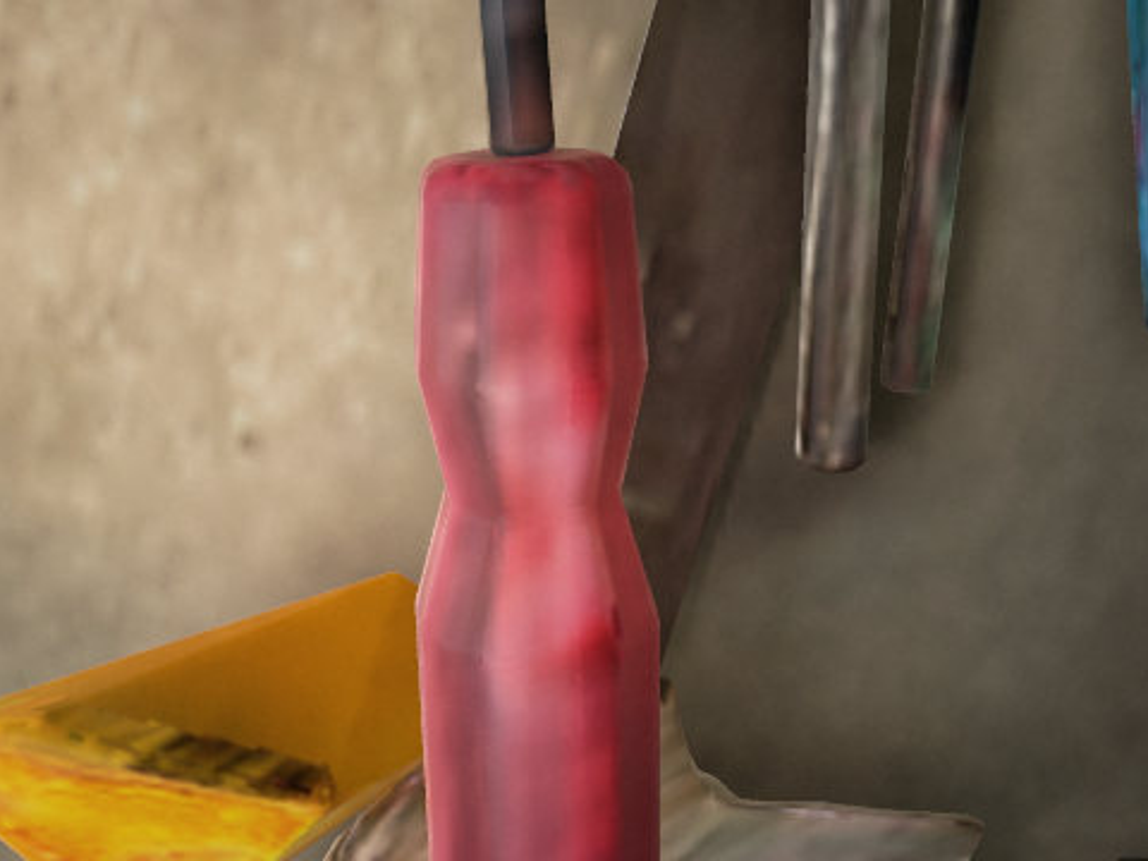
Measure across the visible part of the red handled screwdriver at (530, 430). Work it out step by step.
Real span ≈ 1.8 cm
Opposite edges: (431, 431), (633, 429)
Span in the image = √((633 − 431)² + (431 − 429)²) = 202 px
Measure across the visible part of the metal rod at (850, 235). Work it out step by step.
Real span ≈ 1.3 cm
Opposite edges: (804, 234), (877, 237)
Span in the image = √((877 − 804)² + (237 − 234)²) = 73 px
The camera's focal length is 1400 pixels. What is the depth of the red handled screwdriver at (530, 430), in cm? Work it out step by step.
Distance from the camera = focal length × real span ÷ span in the image = 1400 × 1.8 ÷ 202 = 12.5 cm
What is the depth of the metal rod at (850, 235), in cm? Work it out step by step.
Distance from the camera = focal length × real span ÷ span in the image = 1400 × 1.3 ÷ 73 = 24.9 cm
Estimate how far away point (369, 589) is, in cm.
26.5
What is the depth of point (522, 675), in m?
0.12
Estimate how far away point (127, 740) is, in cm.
22.8
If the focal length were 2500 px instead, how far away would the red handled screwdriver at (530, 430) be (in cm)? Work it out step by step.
Distance from the camera = focal length × real span ÷ span in the image = 2500 × 1.8 ÷ 202 = 22.3 cm
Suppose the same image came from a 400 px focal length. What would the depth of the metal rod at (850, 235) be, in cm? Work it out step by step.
Distance from the camera = focal length × real span ÷ span in the image = 400 × 1.3 ÷ 73 = 7.1 cm
